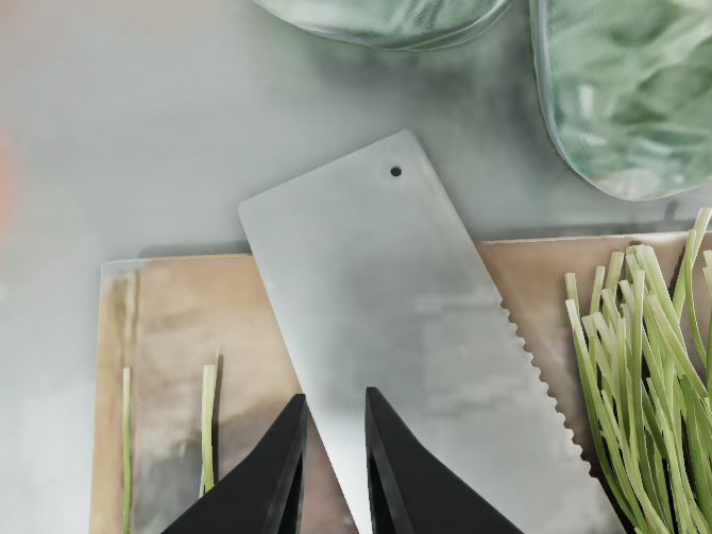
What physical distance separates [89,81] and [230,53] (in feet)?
0.279

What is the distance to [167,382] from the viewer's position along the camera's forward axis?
17.2 centimetres

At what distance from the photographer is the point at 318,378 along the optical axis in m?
0.171

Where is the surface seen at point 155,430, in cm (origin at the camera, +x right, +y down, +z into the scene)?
(-9.0, 7.3, 16.9)

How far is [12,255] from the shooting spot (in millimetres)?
207

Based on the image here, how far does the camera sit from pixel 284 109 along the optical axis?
22.6 centimetres

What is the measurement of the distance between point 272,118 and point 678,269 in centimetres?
21.9

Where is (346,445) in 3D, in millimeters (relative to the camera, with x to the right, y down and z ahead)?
(-4, 76, 166)

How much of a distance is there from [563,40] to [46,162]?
27.8 centimetres

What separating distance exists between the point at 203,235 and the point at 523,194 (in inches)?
7.02

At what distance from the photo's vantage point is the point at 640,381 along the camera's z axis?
0.167m

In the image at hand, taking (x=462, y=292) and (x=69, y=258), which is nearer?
(x=462, y=292)

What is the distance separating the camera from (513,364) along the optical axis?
175mm

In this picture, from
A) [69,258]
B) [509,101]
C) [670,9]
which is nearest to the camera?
[670,9]

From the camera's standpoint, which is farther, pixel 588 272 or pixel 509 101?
pixel 509 101

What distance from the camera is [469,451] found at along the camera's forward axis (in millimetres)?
167

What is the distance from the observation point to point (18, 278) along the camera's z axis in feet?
0.672
